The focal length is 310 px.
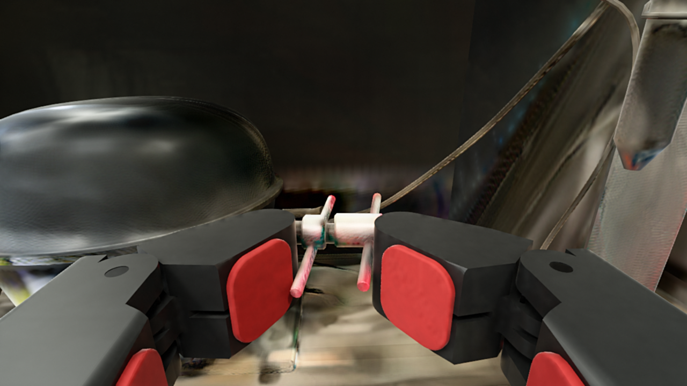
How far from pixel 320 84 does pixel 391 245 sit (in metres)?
0.256

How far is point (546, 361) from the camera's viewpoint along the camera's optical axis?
0.068 m

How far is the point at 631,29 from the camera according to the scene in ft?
0.425

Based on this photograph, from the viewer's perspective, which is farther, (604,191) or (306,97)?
(306,97)

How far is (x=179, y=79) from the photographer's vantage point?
1.066 ft

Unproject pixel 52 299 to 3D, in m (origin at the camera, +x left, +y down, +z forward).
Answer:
(0.074, 0.027, 0.080)

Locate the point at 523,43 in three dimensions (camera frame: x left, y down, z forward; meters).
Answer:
(-0.133, -0.111, 0.233)

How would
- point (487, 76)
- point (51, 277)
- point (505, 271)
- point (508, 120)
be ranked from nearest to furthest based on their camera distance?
point (505, 271) → point (51, 277) → point (508, 120) → point (487, 76)

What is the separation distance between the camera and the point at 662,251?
0.176 meters

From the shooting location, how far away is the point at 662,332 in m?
0.068

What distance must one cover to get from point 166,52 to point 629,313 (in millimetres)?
384

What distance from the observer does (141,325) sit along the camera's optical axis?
0.237 ft

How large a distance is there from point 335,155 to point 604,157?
0.249m

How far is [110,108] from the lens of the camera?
16.6 cm

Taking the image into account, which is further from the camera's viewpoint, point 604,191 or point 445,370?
point 445,370

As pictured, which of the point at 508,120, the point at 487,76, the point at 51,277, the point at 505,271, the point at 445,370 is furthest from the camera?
the point at 487,76

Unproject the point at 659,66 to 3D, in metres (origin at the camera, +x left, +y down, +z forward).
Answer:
(-0.116, -0.047, 0.115)

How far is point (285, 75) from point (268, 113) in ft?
0.143

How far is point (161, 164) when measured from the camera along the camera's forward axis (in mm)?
157

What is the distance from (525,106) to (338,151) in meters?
0.187

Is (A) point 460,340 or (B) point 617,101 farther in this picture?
(B) point 617,101

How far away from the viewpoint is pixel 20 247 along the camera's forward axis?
0.149 meters

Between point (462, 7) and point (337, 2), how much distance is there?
0.124 meters
